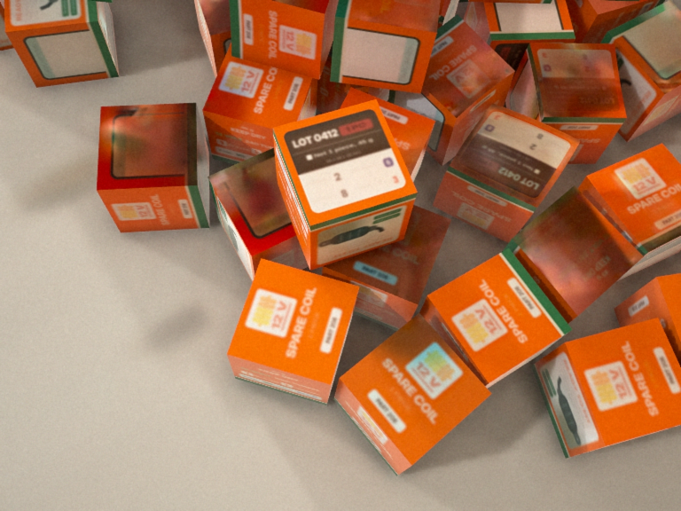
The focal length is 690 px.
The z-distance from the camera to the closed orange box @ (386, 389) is 303 millimetres.
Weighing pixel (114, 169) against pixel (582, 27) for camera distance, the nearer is pixel (114, 169).
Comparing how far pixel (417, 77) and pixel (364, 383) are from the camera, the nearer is pixel (364, 383).
